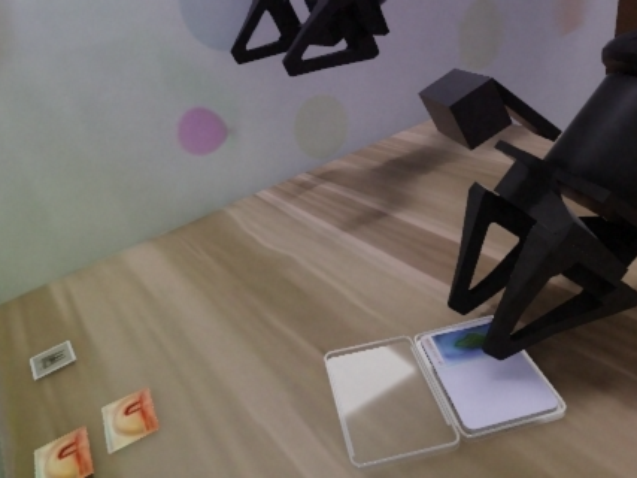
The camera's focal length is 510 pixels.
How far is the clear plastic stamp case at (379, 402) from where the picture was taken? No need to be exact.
29 cm
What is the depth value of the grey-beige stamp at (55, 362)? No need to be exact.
38 cm
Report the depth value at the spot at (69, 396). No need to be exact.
34 cm
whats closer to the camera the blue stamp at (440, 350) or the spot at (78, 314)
the blue stamp at (440, 350)
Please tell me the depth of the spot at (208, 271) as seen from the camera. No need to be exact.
45 cm
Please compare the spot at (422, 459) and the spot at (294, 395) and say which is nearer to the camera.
the spot at (422, 459)
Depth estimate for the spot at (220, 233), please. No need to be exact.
51 cm
